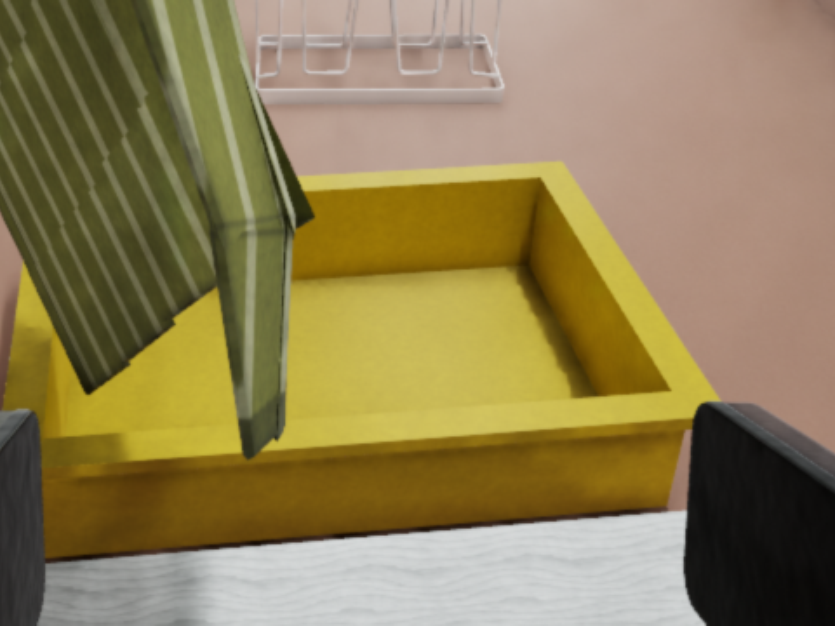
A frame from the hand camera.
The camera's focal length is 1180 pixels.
How far should the hand move laterally to line up with the surface at (282, 207) in millimetres? left by 9
Is the surface at (169, 607) to the gripper's left or to its right? left
For alignment with the surface at (282, 207), how much vertical motion in the tool frame does the gripper need in millimetres? up by 10
